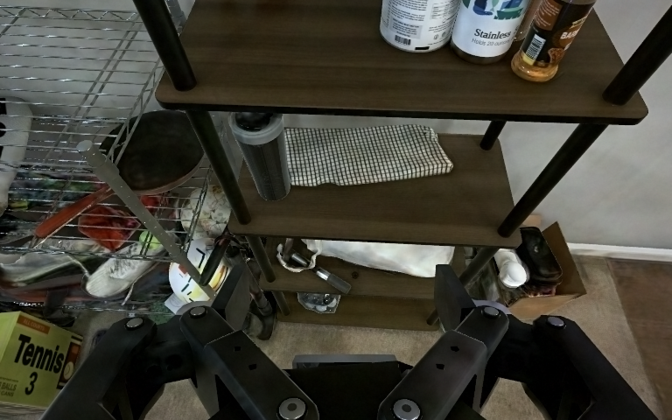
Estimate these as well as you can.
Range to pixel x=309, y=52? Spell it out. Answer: four hundred ninety-four millimetres
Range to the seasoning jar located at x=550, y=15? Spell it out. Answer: three hundred ninety-nine millimetres
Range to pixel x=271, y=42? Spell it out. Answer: five hundred six millimetres
